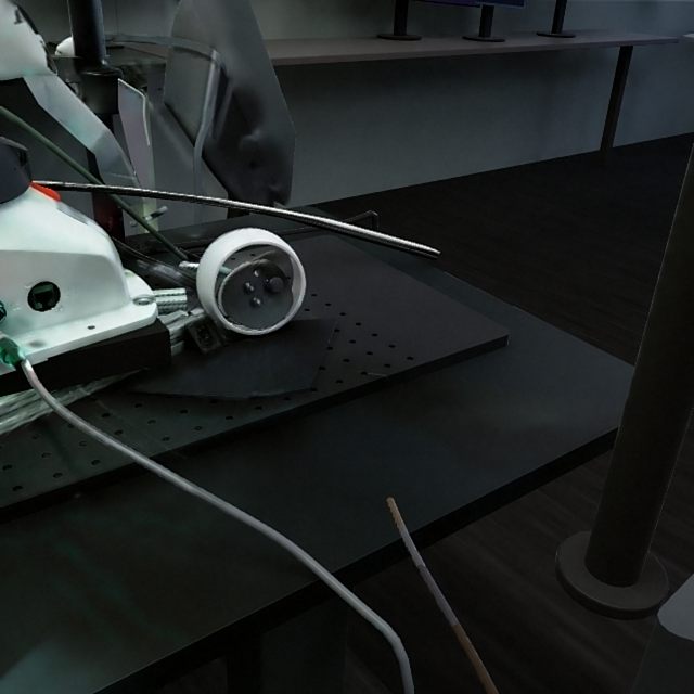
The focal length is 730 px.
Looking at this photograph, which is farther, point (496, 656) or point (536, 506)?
point (536, 506)

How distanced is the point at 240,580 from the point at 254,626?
27mm

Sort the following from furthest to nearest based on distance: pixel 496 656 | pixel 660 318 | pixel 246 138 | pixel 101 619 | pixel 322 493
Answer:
pixel 246 138 > pixel 496 656 > pixel 322 493 > pixel 101 619 > pixel 660 318

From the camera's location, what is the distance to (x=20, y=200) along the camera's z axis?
1.682 ft

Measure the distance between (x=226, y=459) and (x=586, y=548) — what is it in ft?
0.817

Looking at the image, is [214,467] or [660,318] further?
[214,467]

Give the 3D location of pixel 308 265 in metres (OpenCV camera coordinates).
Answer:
(-0.043, -0.092, 0.820)

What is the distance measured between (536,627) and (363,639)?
31.4 cm

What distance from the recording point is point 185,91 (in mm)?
1447

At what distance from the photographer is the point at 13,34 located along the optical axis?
0.653 m

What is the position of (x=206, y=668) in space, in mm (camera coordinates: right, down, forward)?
(-232, 532, 1212)

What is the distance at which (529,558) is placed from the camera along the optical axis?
4.820ft

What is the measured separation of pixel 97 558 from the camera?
0.436 meters

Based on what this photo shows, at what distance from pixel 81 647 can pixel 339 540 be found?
15.8 cm

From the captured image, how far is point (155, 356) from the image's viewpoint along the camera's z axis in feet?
1.873

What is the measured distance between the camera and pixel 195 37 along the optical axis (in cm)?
141.7

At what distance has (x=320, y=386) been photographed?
23.39 inches

